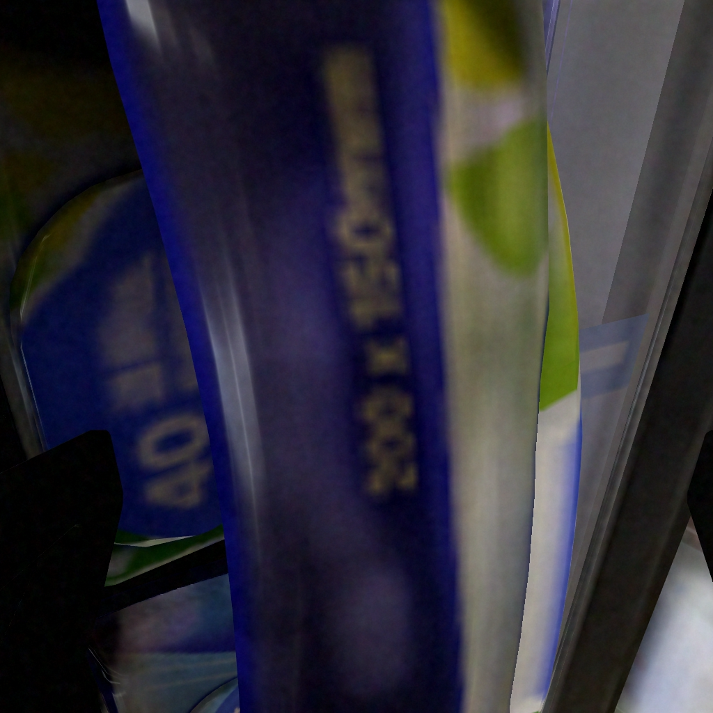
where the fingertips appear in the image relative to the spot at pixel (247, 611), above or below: above
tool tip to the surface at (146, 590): 0.208 m
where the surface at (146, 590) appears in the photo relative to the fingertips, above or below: below
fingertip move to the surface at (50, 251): left 0.070 m, then up 0.017 m, then forward 0.046 m
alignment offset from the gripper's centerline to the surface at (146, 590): left 0.092 m, then down 0.152 m
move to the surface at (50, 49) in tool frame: left 0.067 m, then up 0.053 m, then forward 0.061 m
